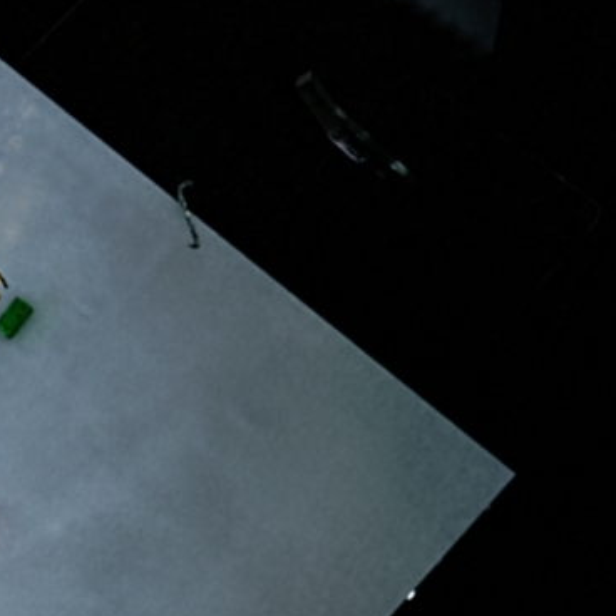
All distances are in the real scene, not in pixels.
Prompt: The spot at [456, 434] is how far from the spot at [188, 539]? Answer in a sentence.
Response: The Euclidean distance from the spot at [188, 539] to the spot at [456, 434] measures 22.5 cm.

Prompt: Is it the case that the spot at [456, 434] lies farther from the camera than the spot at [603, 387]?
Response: Nope.

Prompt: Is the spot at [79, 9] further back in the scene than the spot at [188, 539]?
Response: Yep.

